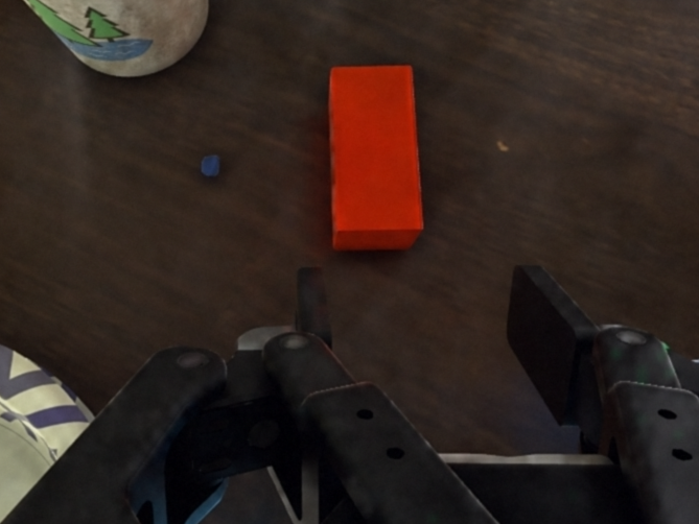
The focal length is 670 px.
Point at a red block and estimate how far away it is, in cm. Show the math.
Position in the image: (366, 151)
Opposite edges: (372, 66), (378, 249)
Span in pixels = sqrt((378 - 372)**2 + (249 - 66)**2) = 183 px
True span ~ 6.3 cm
Depth = focal length * true span / span in pixels = 670 * 6.3 / 183 = 23.1 cm
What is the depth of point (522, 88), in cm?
26.0
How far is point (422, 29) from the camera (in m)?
0.268
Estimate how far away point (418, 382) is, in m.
0.230
